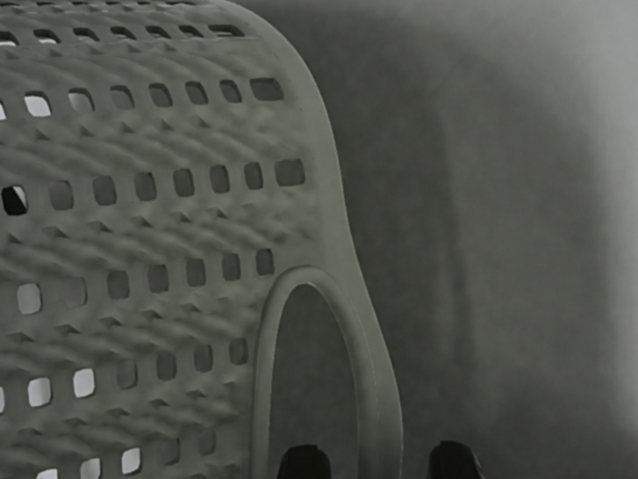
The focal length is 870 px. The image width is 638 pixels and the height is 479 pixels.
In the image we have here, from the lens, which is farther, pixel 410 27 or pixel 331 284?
pixel 410 27

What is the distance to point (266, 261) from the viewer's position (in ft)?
0.68

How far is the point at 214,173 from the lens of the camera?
221mm

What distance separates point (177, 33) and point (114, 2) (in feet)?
0.05

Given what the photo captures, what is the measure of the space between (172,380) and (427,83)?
0.07m

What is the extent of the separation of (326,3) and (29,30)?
0.07m

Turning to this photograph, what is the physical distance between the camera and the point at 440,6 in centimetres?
14.5

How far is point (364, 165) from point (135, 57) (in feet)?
0.22

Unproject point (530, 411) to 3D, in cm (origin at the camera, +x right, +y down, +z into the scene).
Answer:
(3.5, 2.8, 14.2)

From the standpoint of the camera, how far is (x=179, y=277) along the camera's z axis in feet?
0.35

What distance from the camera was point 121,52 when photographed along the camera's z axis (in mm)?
110

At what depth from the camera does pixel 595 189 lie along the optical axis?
0.12 m

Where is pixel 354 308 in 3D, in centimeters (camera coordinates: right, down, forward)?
(0.5, 1.0, 12.0)

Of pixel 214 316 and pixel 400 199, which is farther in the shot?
pixel 400 199

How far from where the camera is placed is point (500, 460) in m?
0.15

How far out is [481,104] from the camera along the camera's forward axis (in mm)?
140

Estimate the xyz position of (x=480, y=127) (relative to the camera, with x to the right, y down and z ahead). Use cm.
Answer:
(2.6, -1.8, 14.1)

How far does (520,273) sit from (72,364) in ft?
0.24

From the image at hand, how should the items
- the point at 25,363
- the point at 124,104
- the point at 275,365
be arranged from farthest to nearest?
the point at 124,104
the point at 275,365
the point at 25,363

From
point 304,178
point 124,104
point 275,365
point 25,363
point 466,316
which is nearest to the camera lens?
point 25,363

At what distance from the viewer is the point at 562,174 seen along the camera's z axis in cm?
12.9

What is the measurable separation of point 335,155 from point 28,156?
40 mm

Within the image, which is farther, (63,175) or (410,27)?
(410,27)
